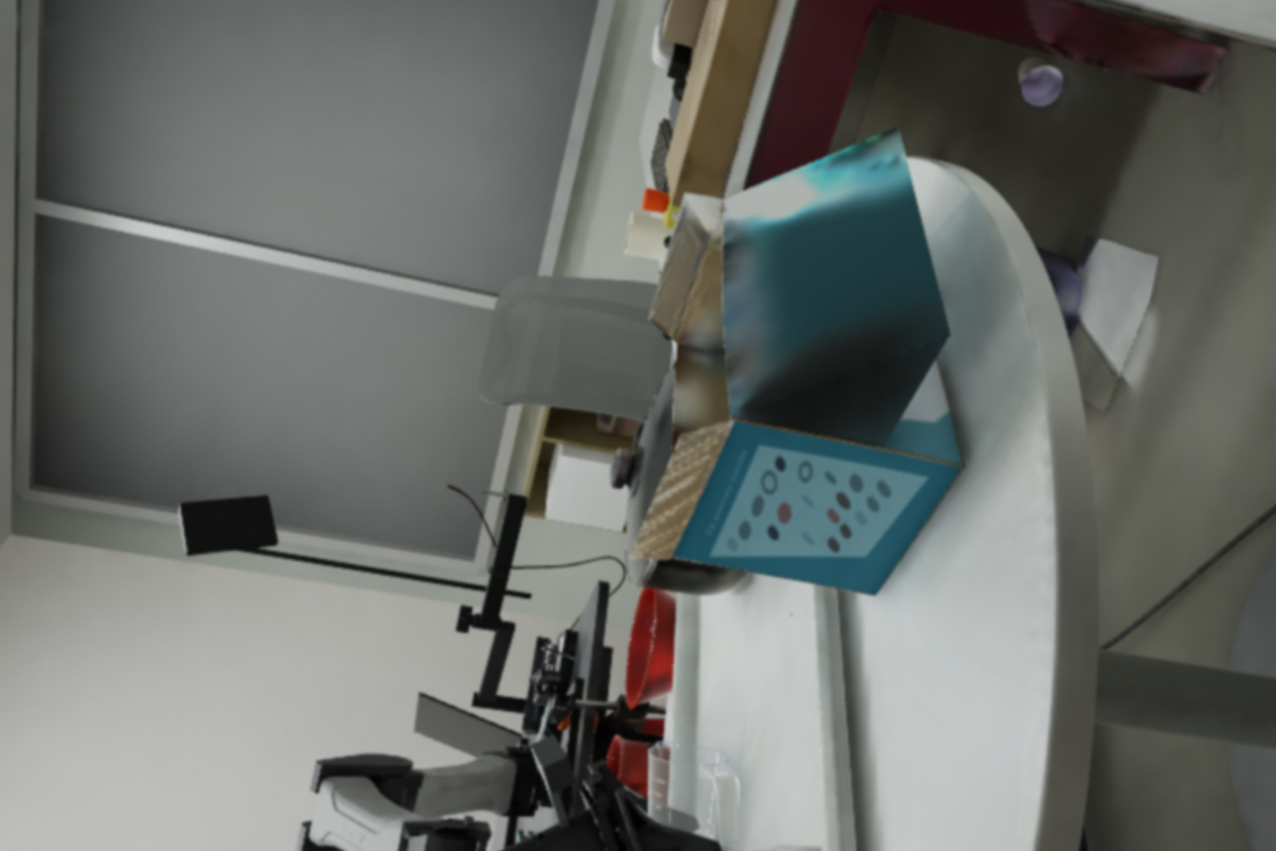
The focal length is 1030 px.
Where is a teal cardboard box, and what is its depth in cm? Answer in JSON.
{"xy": [763, 386], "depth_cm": 64.4}
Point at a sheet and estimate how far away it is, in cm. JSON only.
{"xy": [1106, 346], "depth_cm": 186.7}
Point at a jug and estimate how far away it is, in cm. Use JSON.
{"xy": [704, 799], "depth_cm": 99.2}
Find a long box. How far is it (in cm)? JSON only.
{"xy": [738, 13], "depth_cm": 160.5}
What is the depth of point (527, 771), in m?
1.373
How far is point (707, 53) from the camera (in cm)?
169.2
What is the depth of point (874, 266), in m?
0.665
